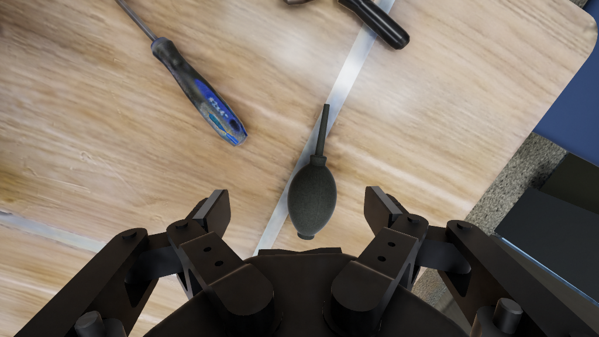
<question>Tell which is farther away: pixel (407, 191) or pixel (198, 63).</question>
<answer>Pixel (407, 191)</answer>
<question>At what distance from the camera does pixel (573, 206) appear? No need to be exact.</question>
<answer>Roughly 106 centimetres</answer>
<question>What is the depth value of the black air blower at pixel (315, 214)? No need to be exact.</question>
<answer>Roughly 23 centimetres</answer>
